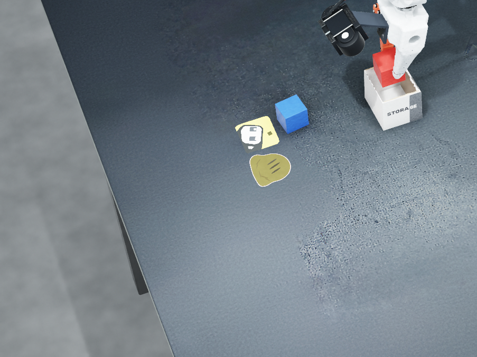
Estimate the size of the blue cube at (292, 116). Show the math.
Actual size ≈ 4.0 cm
Endpoints: (285, 99), (298, 129)
Apparent size = √((298 − 285)² + (129 − 99)²) = 33 px
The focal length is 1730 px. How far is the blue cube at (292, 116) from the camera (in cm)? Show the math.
Depth = focal length × actual size ÷ apparent size = 1730 × 4.0 ÷ 33 = 209.7 cm
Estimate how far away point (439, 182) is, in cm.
203.3
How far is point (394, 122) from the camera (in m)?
2.085
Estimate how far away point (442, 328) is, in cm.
190.1
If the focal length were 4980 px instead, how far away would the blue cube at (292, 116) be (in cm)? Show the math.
Depth = focal length × actual size ÷ apparent size = 4980 × 4.0 ÷ 33 = 603.6 cm
